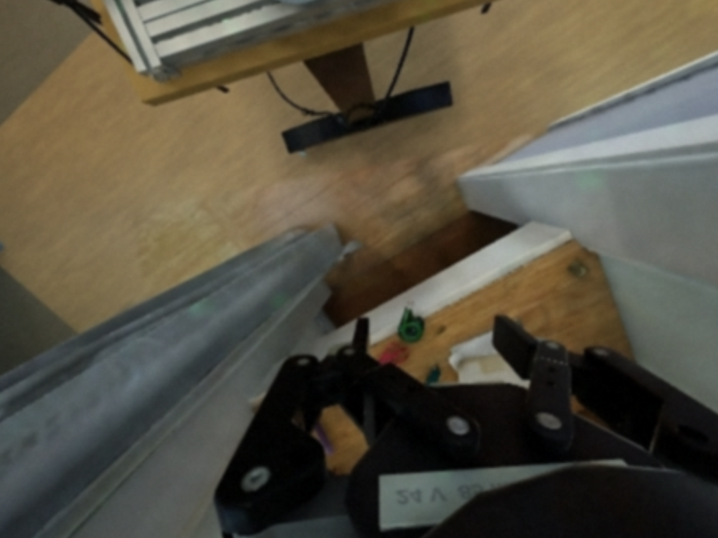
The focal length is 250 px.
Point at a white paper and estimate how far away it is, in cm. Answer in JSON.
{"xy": [467, 348], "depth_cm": 51.2}
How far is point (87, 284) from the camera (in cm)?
126.9
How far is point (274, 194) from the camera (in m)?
1.116
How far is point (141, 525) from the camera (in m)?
0.353
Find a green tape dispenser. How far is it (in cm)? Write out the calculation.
Location: (405, 326)
Edge pixels: (411, 300), (411, 342)
Size in the image = 342 − 300 = 42 px
True size ≈ 8.1 cm
Distance from the camera = focal length × true size / size in the image = 250 × 8.1 / 42 = 48.2 cm
